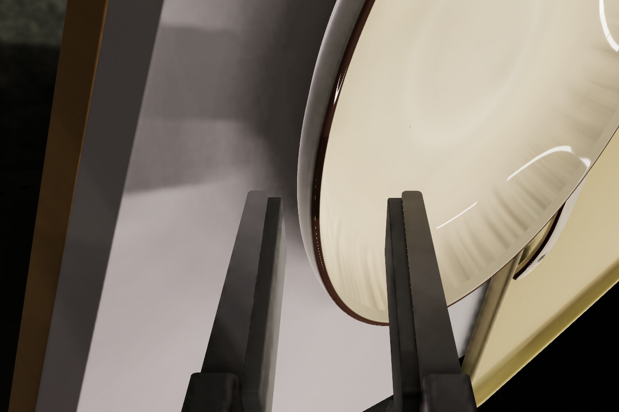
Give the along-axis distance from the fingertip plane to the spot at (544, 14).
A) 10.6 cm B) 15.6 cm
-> A) 10.6 cm
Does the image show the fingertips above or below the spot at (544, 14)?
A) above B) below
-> B) below
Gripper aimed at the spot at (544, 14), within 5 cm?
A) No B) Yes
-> A) No
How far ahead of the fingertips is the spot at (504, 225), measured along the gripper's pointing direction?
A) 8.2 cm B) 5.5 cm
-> A) 8.2 cm
